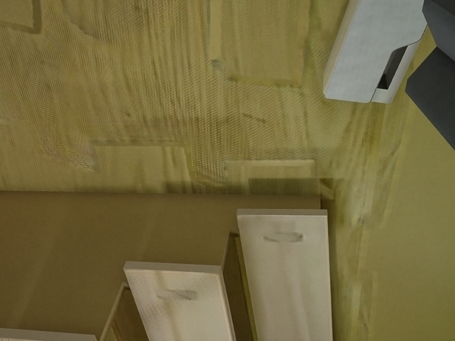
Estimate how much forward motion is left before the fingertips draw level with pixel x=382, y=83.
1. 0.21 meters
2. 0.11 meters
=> 1
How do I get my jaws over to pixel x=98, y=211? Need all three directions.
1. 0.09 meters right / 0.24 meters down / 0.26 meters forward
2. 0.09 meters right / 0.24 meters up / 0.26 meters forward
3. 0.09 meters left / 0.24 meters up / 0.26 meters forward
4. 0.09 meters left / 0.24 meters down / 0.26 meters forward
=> 4
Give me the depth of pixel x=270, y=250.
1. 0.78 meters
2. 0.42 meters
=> 2
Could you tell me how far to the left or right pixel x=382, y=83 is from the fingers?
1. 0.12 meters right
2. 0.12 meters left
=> 1
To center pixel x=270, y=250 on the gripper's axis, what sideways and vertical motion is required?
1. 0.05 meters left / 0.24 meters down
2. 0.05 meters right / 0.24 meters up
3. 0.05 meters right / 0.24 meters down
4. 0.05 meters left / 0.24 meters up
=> 3
